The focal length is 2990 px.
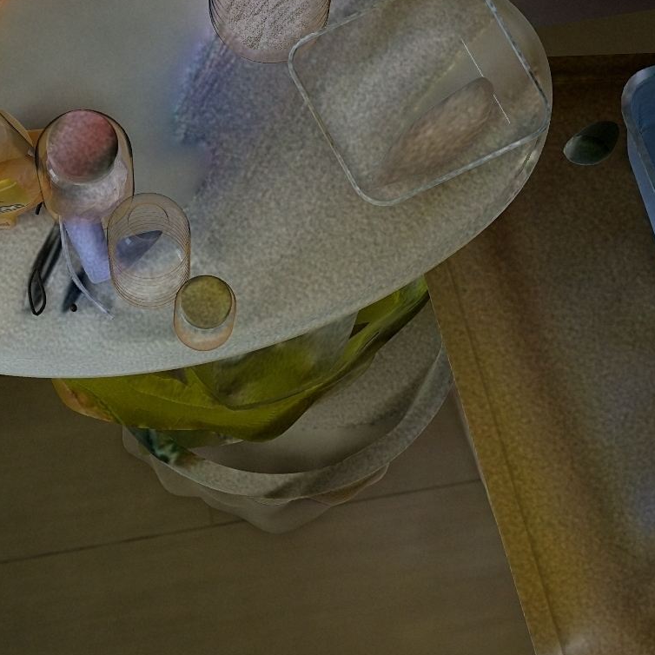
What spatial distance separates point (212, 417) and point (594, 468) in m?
0.302

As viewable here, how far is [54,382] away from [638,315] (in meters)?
0.470

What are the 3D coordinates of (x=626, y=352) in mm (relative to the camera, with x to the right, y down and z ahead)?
(237, 20, 2370)

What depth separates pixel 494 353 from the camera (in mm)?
2352

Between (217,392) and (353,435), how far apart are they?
174mm

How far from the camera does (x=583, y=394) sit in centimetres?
235.5

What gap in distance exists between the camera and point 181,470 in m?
2.420

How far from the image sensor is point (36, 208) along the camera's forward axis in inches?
82.38

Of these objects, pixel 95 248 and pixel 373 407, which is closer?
pixel 95 248

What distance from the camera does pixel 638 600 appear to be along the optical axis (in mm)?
2317

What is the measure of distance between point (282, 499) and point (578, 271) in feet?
1.087

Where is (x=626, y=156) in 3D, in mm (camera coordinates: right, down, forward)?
(241, -138, 2413)

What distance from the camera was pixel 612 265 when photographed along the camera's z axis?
7.834 ft

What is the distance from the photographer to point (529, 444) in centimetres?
233.6

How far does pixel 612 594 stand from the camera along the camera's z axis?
231.5 cm

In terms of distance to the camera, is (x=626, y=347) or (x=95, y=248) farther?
(x=626, y=347)
